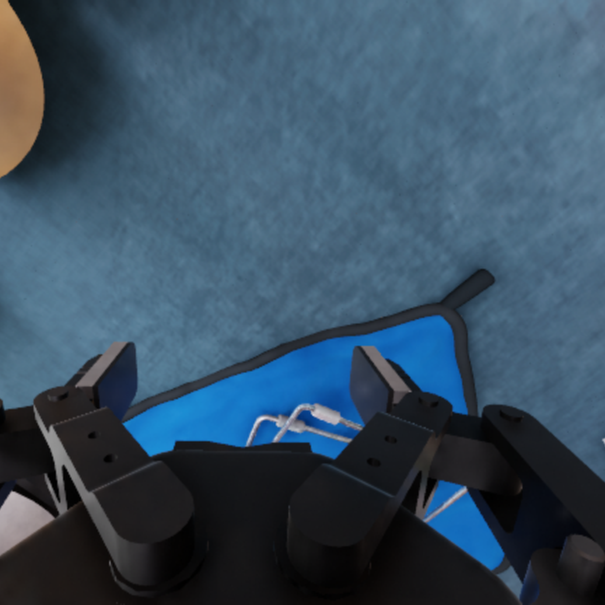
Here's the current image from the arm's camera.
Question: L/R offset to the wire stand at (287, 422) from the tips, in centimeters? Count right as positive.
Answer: +2.9

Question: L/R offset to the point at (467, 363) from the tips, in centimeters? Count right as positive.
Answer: +15.1

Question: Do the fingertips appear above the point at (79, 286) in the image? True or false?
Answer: false

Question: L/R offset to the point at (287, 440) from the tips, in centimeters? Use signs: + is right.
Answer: +3.2

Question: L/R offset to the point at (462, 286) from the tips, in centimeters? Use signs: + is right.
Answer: +13.7

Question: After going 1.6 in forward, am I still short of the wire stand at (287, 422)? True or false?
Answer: true

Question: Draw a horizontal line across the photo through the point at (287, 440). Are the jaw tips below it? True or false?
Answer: false

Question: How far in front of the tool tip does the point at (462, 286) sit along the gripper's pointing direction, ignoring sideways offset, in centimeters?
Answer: 9.2

